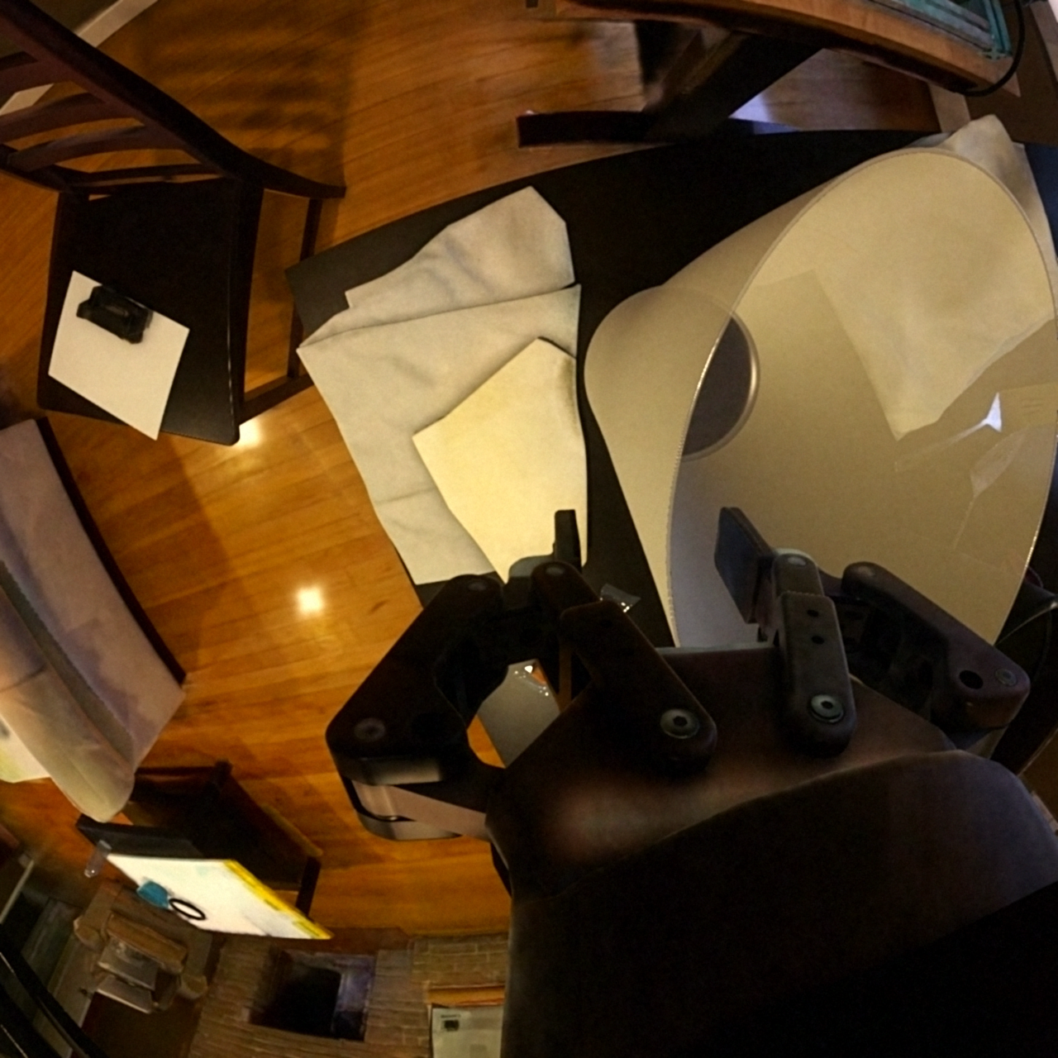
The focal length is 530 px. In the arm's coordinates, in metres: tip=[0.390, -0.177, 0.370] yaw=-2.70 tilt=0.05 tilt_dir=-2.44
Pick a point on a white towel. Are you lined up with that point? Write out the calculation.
White towel: at (439, 363)
Spot straight below the gripper: (569, 386)
Error right in the image ≈ -0.108 m
Error up in the image ≈ 0.024 m
Image right, in the arm's axes = (cos(yaw), sin(yaw)) = (cos(-2.70), sin(-2.70)) = (-0.904, -0.427)
Image up, in the arm's axes = (-sin(yaw), cos(yaw)) = (0.427, -0.904)
Move = error right × image right + error up × image up = -0.108 × (-0.904, -0.427) + 0.024 × (0.427, -0.904) = (0.108, 0.024) m
New position = tip + move = (0.390, -0.177) + (0.108, 0.024) = (0.498, -0.153) m
Distance to move = √(0.108² + 0.024²) = 0.111 m
Lined up (within 0.02 m)? 0.111 ≥ 0.02, so no
